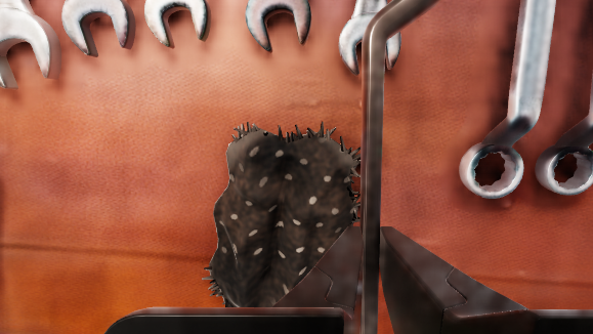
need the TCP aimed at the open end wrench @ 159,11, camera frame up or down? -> Up.
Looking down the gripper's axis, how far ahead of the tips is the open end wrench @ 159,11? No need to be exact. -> Around 6 cm.
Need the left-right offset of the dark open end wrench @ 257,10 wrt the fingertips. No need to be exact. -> Left by 4 cm.
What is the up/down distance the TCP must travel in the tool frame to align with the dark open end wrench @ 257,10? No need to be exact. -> Up by 8 cm.
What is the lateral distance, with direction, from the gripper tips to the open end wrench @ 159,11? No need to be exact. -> Left by 9 cm.
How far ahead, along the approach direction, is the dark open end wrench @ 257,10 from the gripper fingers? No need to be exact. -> Around 6 cm.
